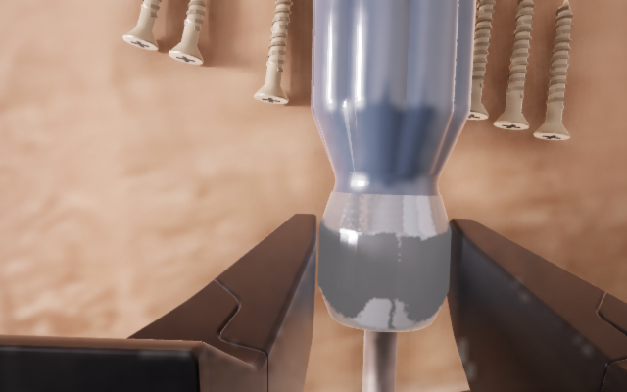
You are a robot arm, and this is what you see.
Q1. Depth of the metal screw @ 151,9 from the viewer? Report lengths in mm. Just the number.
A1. 121

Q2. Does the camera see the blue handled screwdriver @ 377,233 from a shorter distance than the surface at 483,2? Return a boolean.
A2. true

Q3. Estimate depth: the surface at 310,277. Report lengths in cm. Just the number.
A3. 9

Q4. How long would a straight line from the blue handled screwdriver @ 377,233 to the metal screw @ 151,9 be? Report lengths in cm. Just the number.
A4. 7

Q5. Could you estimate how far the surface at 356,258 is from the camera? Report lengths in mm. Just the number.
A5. 95

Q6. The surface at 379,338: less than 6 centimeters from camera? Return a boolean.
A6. false

